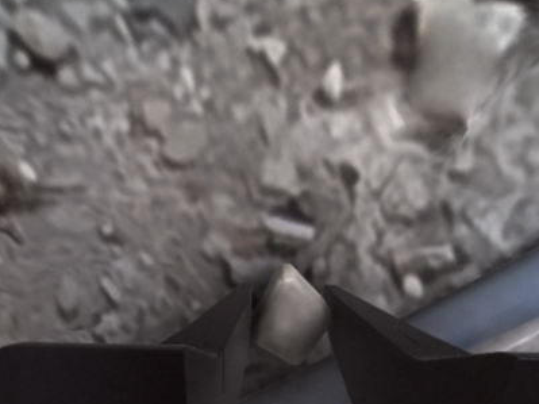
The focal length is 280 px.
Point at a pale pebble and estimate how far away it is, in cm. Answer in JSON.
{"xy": [285, 337], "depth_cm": 9.6}
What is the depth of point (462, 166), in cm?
10.4
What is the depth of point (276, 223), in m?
0.110
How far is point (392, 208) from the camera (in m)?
0.109
